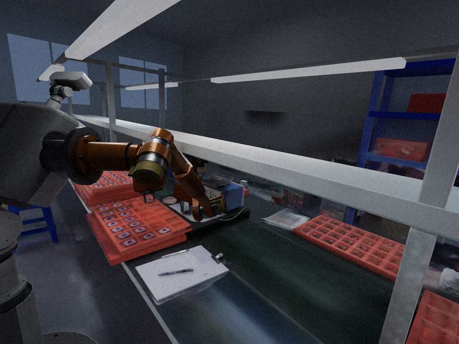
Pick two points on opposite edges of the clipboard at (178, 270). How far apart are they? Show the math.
Actual size ~ 32.1 cm
Endpoints: (145, 284), (221, 253)
Size in the image = sqrt((221 - 145)**2 + (284 - 253)**2) = 82 px
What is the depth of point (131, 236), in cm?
104.0
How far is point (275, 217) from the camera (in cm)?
145.9
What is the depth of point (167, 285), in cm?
82.9
